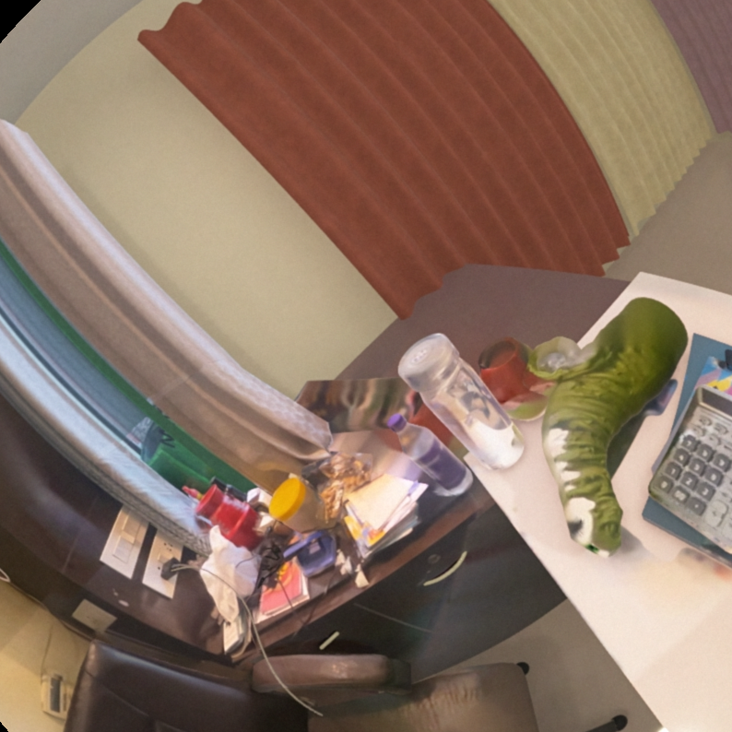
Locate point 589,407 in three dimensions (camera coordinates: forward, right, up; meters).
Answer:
(0.397, 0.283, -0.051)

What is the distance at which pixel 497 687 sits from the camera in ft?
1.46

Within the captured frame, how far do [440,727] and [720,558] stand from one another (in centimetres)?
57.0

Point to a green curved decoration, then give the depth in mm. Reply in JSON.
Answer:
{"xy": [633, 360], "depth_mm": 377}

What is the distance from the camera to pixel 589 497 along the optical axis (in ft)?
1.12

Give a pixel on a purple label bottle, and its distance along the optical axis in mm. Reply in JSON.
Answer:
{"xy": [432, 457], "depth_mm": 563}

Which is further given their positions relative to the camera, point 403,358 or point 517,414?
point 517,414

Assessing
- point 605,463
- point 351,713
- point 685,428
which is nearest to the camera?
point 685,428

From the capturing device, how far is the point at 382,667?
48.7 centimetres

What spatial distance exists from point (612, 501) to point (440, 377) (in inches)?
10.51

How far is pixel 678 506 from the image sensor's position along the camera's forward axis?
256mm

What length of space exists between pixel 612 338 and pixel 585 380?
0.07m

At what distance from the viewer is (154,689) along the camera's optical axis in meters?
0.44

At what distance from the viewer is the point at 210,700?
0.49m

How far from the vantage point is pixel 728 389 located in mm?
294

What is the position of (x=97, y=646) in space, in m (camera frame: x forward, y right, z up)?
(0.442, -0.580, -0.558)

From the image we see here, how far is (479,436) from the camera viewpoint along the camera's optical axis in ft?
1.66

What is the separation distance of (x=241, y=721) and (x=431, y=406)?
798mm

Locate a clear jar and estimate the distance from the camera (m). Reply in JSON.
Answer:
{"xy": [463, 416], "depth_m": 0.486}

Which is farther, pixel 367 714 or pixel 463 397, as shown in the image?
pixel 367 714
